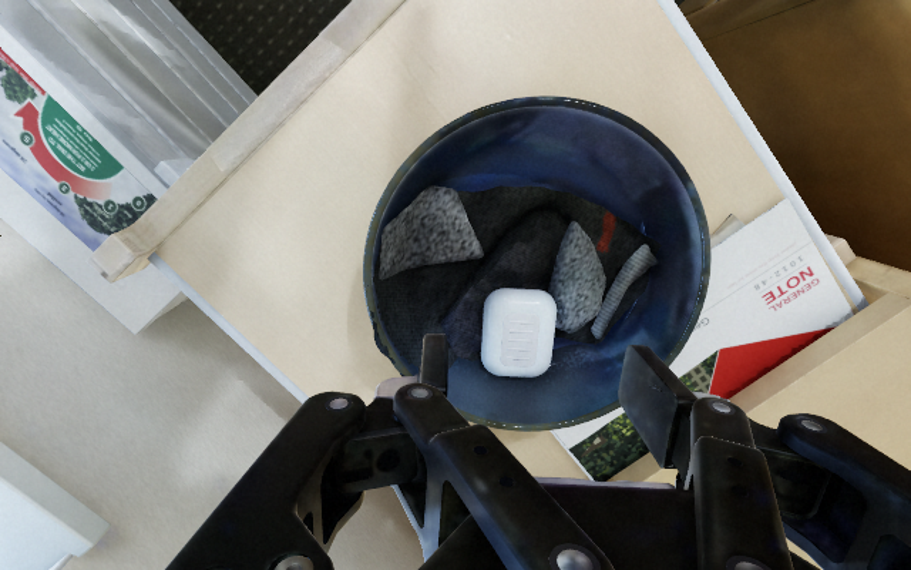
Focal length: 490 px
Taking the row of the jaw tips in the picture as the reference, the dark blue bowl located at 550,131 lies above it.
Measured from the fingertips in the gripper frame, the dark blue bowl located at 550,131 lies 27 millimetres to the right, 76 millimetres up and 127 millimetres forward.
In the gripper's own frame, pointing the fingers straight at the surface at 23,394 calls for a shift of 313 millimetres to the left and 90 millimetres down.
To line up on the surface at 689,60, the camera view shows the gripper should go up.
